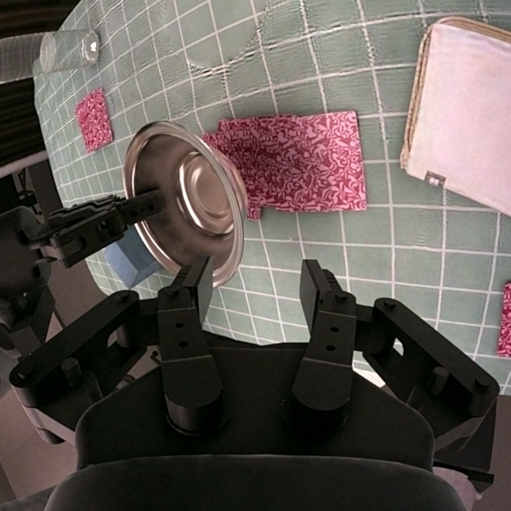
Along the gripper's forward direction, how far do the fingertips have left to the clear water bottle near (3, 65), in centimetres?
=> about 16.7 cm
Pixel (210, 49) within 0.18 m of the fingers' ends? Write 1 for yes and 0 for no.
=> 0
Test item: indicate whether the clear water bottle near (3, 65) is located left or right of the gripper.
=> left
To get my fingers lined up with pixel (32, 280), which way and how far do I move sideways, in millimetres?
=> 187 mm to the left
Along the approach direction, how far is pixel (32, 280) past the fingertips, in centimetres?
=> about 4.9 cm
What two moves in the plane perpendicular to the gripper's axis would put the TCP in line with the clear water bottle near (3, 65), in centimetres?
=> 31.2 cm to the left and 20.0 cm up
